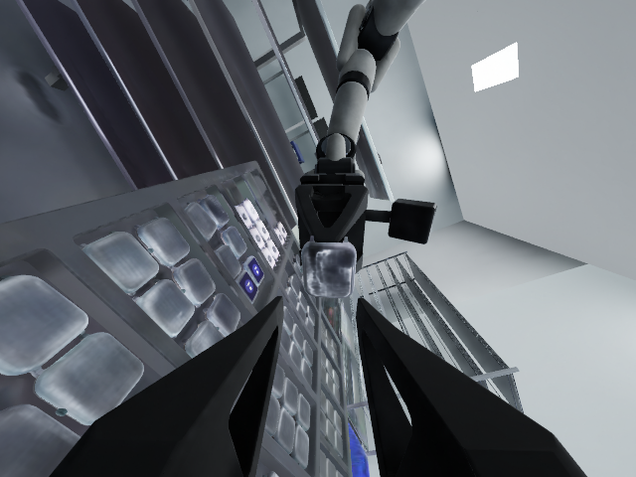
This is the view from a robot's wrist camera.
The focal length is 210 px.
The 3D distance between the dark rack shelf @ (x=218, y=39) and the grey rounded square @ (x=97, y=371) comes to 90.2cm.
Looking through the camera, the grey rounded square @ (x=97, y=371) is about 12.5cm away.
From the look of it, the surface at (x=189, y=467) is 3.6cm from the camera.
The estimated distance from the surface at (x=471, y=448) to the surface at (x=491, y=429) is 0.7cm.
Taking depth into account, the surface at (x=189, y=467) and the surface at (x=558, y=455) are 6.2cm apart.
Of the dark rack shelf @ (x=218, y=39) and the surface at (x=471, y=448), the camera is farther from the dark rack shelf @ (x=218, y=39).
